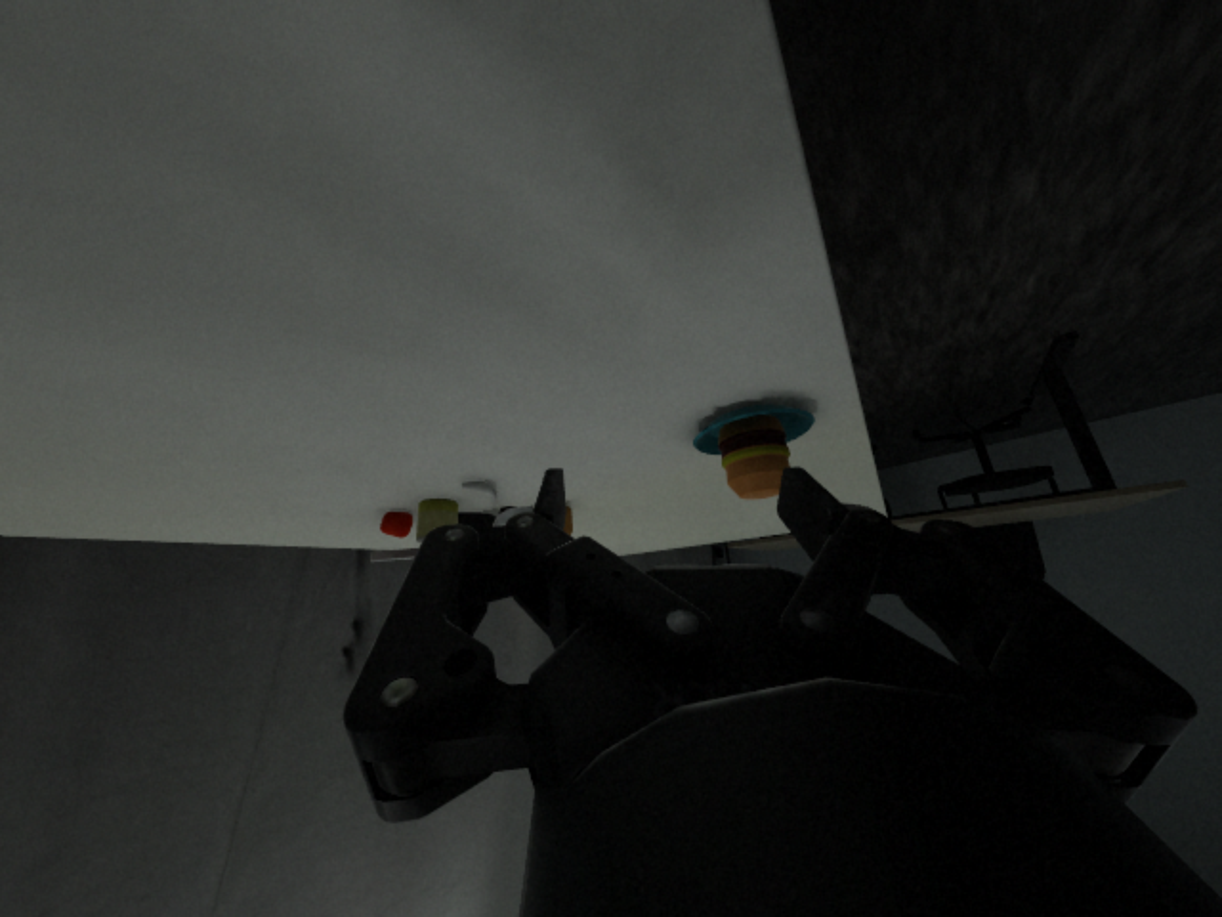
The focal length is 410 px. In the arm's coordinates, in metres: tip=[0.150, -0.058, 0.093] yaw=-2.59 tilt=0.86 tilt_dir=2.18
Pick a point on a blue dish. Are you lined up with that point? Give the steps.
Blue dish: at (795, 426)
Going straight down, the gripper lands at: (648, 316)
Gap right in the picture ≈ 0.138 m
Gap up in the picture ≈ -0.148 m
Picture right, in the arm's axes = (cos(yaw), sin(yaw)) = (cos(-2.59), sin(-2.59)) = (-0.852, -0.524)
Picture up, in the arm's axes = (-sin(yaw), cos(yaw)) = (0.524, -0.852)
Move = gap right × picture right + gap up × picture up = 0.138 × (-0.852, -0.524) + (-0.148) × (0.524, -0.852) = (-0.195, 0.054) m
Goal = tip + move = (0.150, -0.058) + (-0.195, 0.054) = (-0.045, -0.004) m
Distance to move = √((-0.195)² + 0.054²) = 0.202 m
Lined up (within 0.02 m)? 0.202 ≥ 0.02, so no
